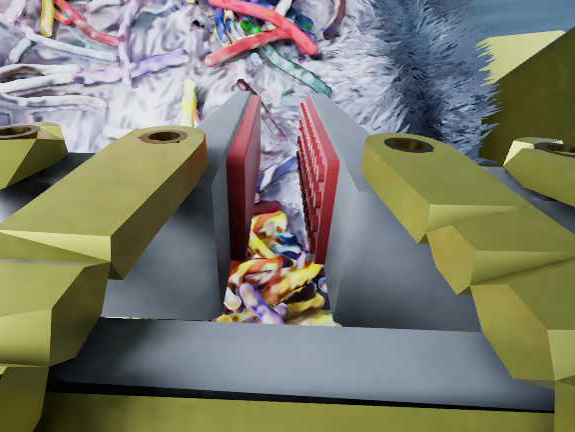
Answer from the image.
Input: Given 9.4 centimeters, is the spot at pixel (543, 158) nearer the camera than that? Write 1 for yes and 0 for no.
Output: 1
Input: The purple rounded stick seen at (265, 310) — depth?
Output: 16.0 centimeters.
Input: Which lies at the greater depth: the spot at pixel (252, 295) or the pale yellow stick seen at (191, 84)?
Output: The pale yellow stick seen at (191, 84).
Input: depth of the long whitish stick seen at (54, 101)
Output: 19.2 centimeters.
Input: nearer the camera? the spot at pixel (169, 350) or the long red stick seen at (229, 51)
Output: The spot at pixel (169, 350).
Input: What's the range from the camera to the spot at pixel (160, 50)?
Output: 20.4 centimeters.
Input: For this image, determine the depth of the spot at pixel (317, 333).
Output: 2.1 centimeters.
